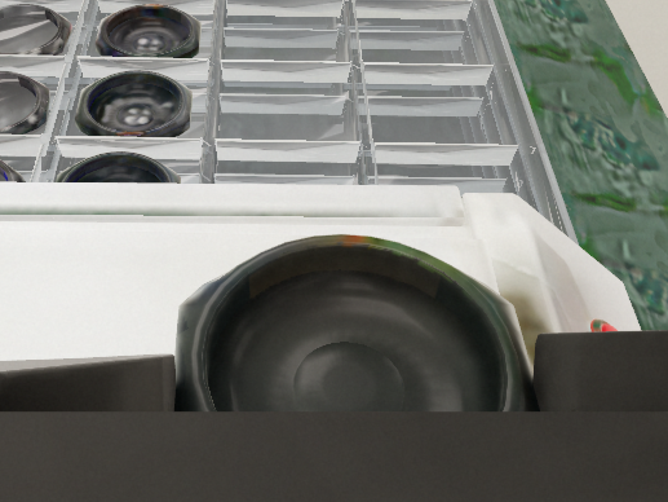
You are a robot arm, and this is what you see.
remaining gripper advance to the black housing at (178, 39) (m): 0.34
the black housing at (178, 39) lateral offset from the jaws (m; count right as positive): -0.05
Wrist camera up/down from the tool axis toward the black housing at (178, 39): up
